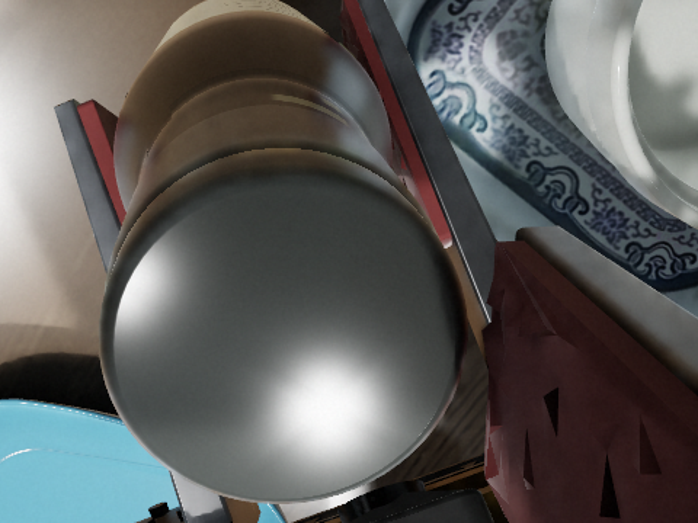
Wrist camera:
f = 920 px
if the hand moves 0.2 m straight ahead, does it still fall short of the spot at [620, 69]
A) Yes
B) No
B)
to point at the spot at [620, 69] how must the gripper move in left right and up down
A) right: 0.086 m, up: 0.011 m
B) left: 0.086 m, up: 0.011 m
A)
Work out how far left or right the spot at [44, 105] is from the claw.
A) left: 0.046 m
B) right: 0.046 m
A)
What is the depth gap between the gripper fingertips and the spot at [44, 105], along the approach direction only?
A) 0.193 m
B) 0.295 m
A)
